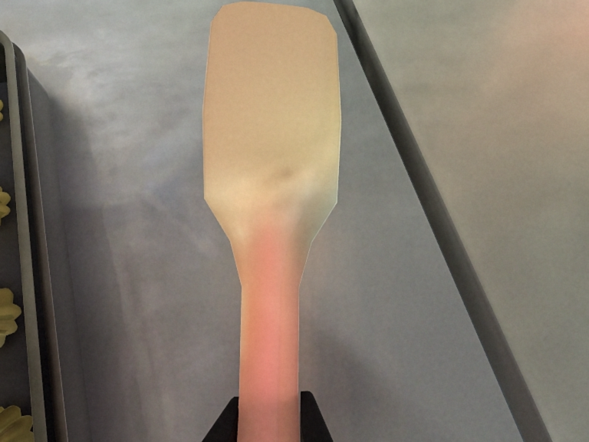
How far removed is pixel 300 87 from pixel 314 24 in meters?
0.032

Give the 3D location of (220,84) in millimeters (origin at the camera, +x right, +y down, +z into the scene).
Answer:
(-26, -49, 109)

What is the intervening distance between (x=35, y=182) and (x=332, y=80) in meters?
0.160

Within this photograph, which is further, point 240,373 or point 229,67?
point 229,67

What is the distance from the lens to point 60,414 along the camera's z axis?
0.423ft

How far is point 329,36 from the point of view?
122 mm

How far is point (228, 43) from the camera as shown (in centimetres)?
11.5

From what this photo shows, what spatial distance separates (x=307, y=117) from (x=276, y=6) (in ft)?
0.174

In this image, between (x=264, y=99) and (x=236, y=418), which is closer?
(x=236, y=418)

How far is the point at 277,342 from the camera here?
0.086m

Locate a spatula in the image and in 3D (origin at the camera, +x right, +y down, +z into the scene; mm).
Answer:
(260, 122), at (-12, -34, 105)

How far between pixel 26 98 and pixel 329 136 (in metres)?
0.184

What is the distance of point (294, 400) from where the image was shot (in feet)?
0.276

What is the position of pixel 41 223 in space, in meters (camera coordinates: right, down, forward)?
(-0.127, 0.001, 0.154)

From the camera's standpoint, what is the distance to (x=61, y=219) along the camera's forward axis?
181mm

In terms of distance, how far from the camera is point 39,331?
0.452 ft

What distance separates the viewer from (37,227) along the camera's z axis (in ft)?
0.501

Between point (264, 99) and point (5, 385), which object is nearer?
point (264, 99)

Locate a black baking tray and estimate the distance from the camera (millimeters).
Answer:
(58, 349), 144 millimeters
